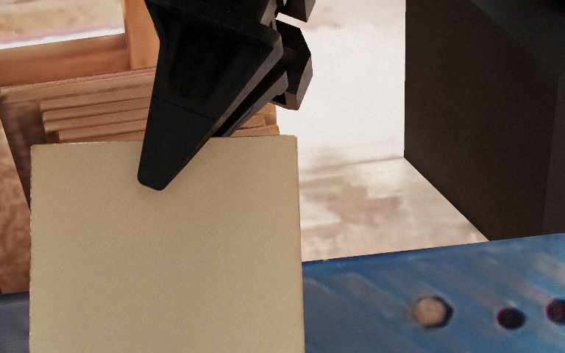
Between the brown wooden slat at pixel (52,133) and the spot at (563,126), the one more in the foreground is the brown wooden slat at pixel (52,133).
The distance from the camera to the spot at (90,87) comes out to 82.6 cm.
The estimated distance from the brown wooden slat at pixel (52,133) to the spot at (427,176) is 35.8 cm.
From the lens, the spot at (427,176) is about 109.4 cm away.
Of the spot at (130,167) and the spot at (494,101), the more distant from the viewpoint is the spot at (494,101).
